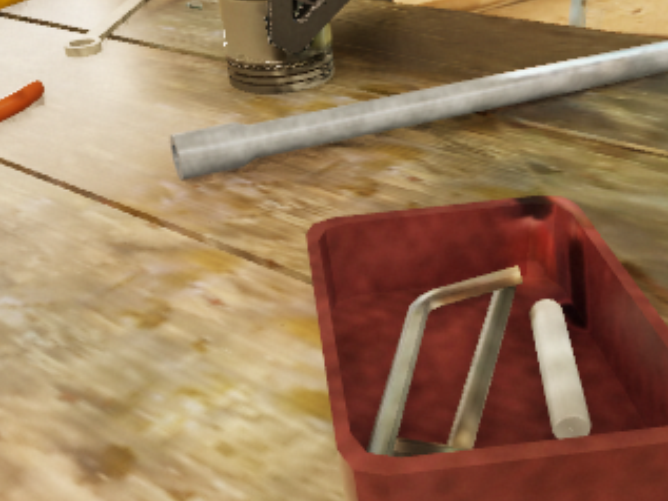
The straight-line distance between the surface at (401, 316) and the short rod @ (555, 367) is 54 mm.
The range from the camera to the metal piston @ (251, 74) is 445 mm.
The short rod @ (555, 367) sits 221 mm from the camera.
